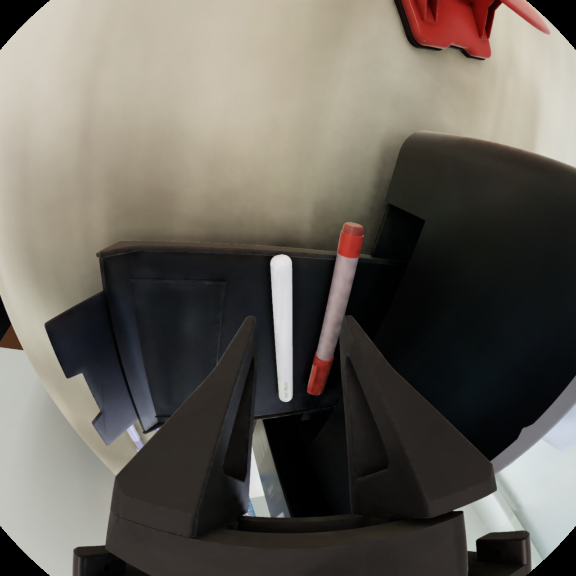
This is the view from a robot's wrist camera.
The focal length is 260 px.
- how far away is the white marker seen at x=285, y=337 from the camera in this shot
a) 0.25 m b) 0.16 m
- b
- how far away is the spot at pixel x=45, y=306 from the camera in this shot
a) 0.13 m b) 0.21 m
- a
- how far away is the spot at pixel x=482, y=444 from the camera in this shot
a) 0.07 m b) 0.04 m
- a
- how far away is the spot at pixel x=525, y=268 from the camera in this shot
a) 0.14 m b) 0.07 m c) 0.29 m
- b
